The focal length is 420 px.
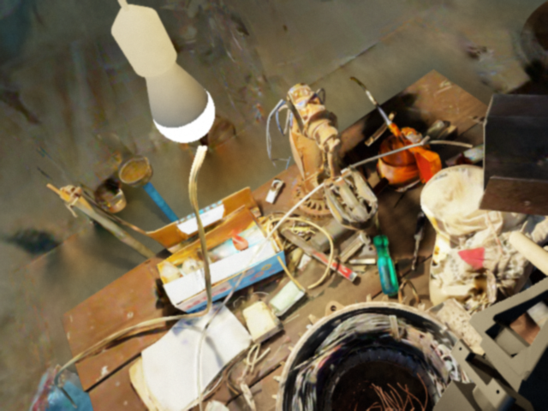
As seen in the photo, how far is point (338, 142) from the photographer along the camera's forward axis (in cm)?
58.4

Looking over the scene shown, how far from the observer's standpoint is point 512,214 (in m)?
0.596

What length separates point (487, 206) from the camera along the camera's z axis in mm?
507

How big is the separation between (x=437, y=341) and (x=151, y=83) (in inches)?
17.33

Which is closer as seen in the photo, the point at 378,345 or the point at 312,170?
the point at 378,345

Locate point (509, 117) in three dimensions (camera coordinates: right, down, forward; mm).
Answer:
(291, -109, 524)

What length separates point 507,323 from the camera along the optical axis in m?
0.316

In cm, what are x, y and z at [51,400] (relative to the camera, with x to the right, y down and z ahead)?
(-80.5, 70.6, 153.5)

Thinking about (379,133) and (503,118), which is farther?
(379,133)

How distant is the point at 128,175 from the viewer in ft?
3.896

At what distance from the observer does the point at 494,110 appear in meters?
0.518

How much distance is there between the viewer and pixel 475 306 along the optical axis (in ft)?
1.961

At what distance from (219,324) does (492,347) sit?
1.682ft

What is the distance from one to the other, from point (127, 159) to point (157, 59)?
36.62 inches

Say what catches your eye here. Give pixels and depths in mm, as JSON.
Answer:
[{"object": "green screwdriver", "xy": [390, 288], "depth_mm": 691}, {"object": "rusty drill stand", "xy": [317, 122], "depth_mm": 588}]

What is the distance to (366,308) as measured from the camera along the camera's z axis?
21.58 inches

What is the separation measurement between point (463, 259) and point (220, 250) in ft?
1.404

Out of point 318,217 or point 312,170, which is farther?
point 318,217
